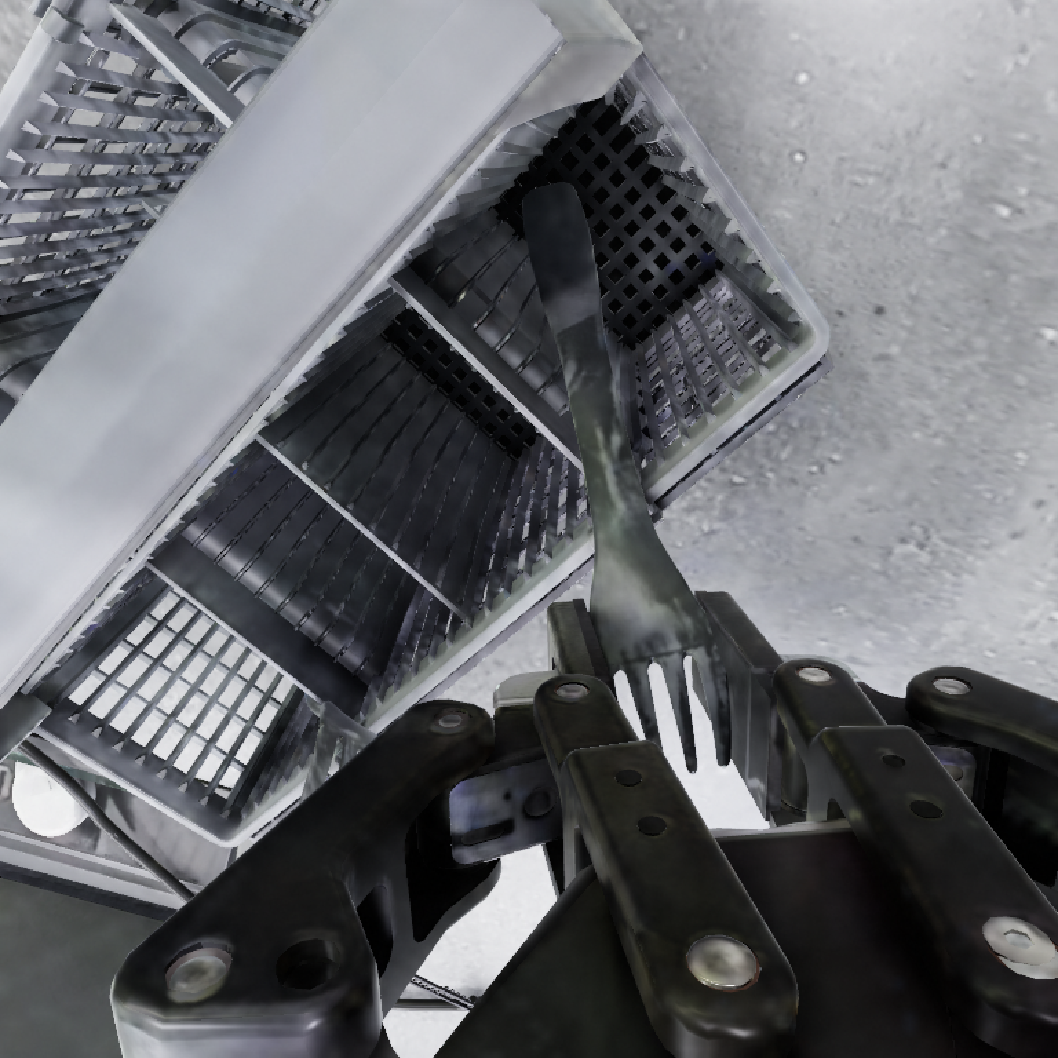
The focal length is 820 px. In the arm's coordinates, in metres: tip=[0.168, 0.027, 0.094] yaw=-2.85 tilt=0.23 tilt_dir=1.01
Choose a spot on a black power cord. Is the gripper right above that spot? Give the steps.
Black power cord: at (51, 769)
Spot straight below the gripper: (630, 425)
Error right in the picture ≈ -0.265 m
Error up in the picture ≈ -0.169 m
Picture right, in the arm's axes = (cos(yaw), sin(yaw)) = (cos(-2.85), sin(-2.85)) = (-0.958, -0.287)
Picture up, in the arm's axes = (-sin(yaw), cos(yaw)) = (0.287, -0.958)
Move = error right * picture right + error up * picture up = -0.265 * (-0.958, -0.287) + (-0.169) * (0.287, -0.958) = (0.205, 0.238) m
New position = tip + move = (0.168, 0.027) + (0.205, 0.238) = (0.373, 0.265) m
Distance to move = sqrt(0.205^2 + 0.238^2) = 0.314 m
Lined up (within 0.02 m)? 0.314 >= 0.02, so no
